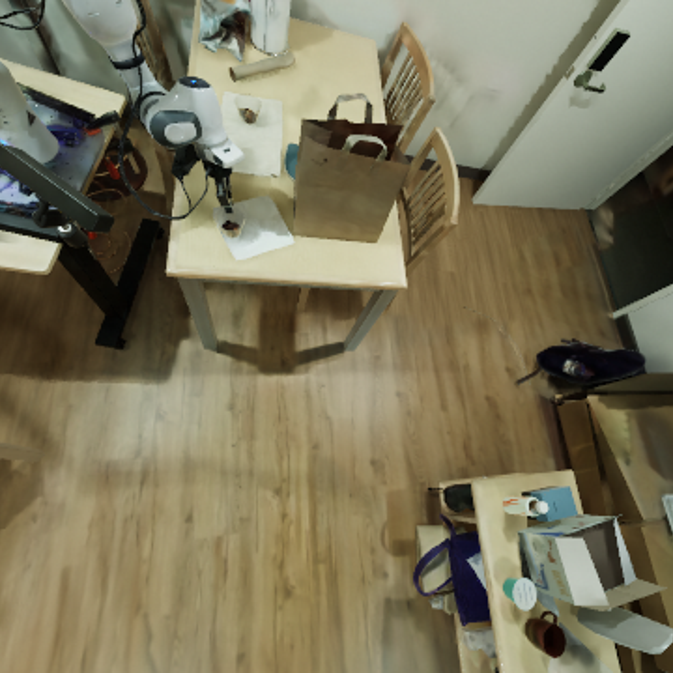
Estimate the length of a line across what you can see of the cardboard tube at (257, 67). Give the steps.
Real span ≈ 27.0 cm
Opposite edges: (230, 75), (294, 58)
Apparent span = √((294 - 230)² + (75 - 58)²) = 66 px
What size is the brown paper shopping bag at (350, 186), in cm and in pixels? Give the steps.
Real span ≈ 44.6 cm
Opposite edges: (345, 240), (361, 93)
Apparent span = √((361 - 345)² + (240 - 93)²) = 148 px
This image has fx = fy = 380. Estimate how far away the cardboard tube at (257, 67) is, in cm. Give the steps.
Depth = focal length · real span / apparent span = 380 · 27.0 / 66 = 155.5 cm
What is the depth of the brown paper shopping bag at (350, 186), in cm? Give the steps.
Depth = focal length · real span / apparent span = 380 · 44.6 / 148 = 114.5 cm
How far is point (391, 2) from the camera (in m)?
1.72
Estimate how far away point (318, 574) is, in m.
1.64
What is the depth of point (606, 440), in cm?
189.9
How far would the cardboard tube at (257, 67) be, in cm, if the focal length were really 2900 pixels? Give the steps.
Depth = focal length · real span / apparent span = 2900 · 27.0 / 66 = 1186.4 cm
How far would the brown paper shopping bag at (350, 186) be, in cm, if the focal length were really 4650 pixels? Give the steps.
Depth = focal length · real span / apparent span = 4650 · 44.6 / 148 = 1401.3 cm
